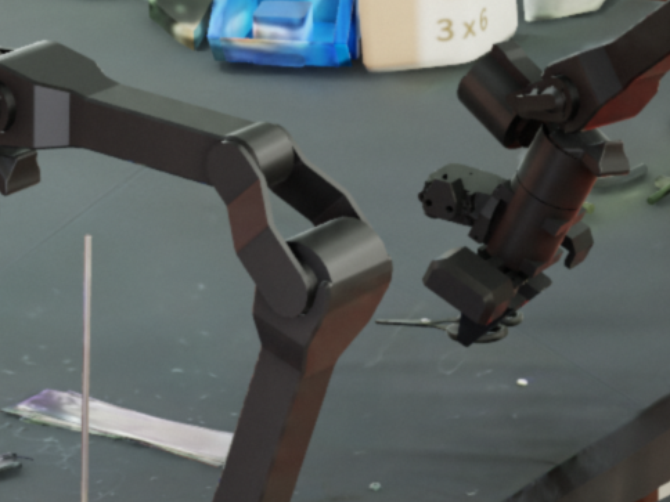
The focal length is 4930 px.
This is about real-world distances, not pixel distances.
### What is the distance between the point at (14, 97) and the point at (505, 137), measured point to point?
~2.4 feet.

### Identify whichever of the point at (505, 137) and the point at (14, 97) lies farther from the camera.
The point at (505, 137).

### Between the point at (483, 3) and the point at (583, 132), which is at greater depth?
The point at (483, 3).

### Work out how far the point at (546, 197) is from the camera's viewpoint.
~12.3 feet.

